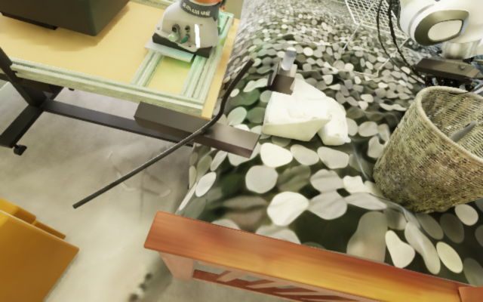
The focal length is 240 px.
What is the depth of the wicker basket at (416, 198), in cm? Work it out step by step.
True size ≈ 32.4 cm
Opposite edges: (427, 87), (427, 212)
Size in the image = 212 - 87 = 125 px
Depth = focal length · true size / size in the image = 240 · 32.4 / 125 = 62.2 cm
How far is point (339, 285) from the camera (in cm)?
41.2
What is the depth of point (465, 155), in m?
0.451
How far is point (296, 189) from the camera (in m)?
0.632
